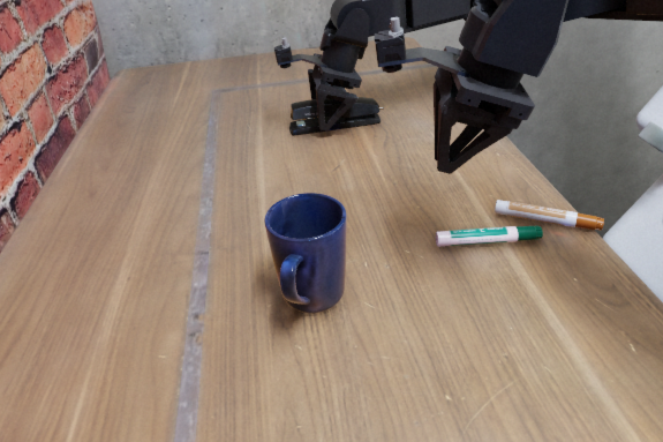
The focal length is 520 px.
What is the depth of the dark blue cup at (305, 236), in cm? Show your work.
Real size ≈ 12.3 cm
Opposite edges: (305, 192), (305, 312)
Apparent size = 312 - 192 = 120 px
Distance from the camera = focal length × real size / apparent size = 520 × 12.3 / 120 = 53.3 cm
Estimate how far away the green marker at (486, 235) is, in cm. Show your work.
Real size ≈ 9.3 cm
Opposite edges: (436, 239), (517, 233)
Apparent size = √((517 - 436)² + (239 - 233)²) = 81 px
Distance from the camera = focal length × real size / apparent size = 520 × 9.3 / 81 = 59.7 cm
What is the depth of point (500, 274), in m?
0.563
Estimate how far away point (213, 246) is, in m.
0.646
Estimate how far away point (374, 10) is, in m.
0.778
